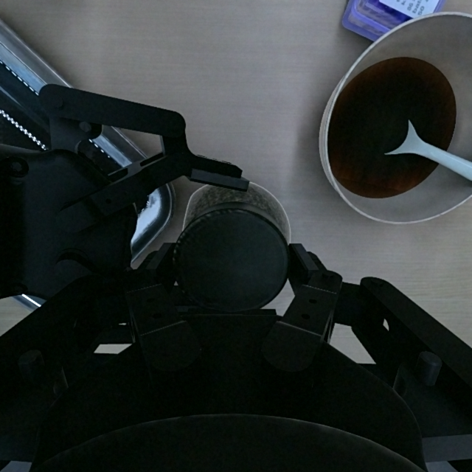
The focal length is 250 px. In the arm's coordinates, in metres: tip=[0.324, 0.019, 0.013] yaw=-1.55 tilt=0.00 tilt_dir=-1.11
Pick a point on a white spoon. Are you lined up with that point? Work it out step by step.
White spoon: at (437, 155)
Spot straight below the gripper: (232, 255)
Offset right in the picture ≈ 0.138 m
Offset up in the picture ≈ 0.059 m
Picture right, in the arm's axes = (cos(yaw), sin(yaw)) = (cos(-1.55), sin(-1.55)) = (0.021, -1.000)
Picture up, in the arm's axes = (-sin(yaw), cos(yaw)) = (1.000, 0.021)
Move = offset right × picture right + offset up × picture up = 0.138 × (0.021, -1.000) + 0.059 × (1.000, 0.021) = (0.062, -0.137) m
Target = tip + move = (0.324, 0.019) + (0.062, -0.137) = (0.386, -0.118) m
Length of the move = √(0.062² + (-0.137)²) = 0.150 m
Lined up (within 0.02 m)? 0.150 ≥ 0.02, so no
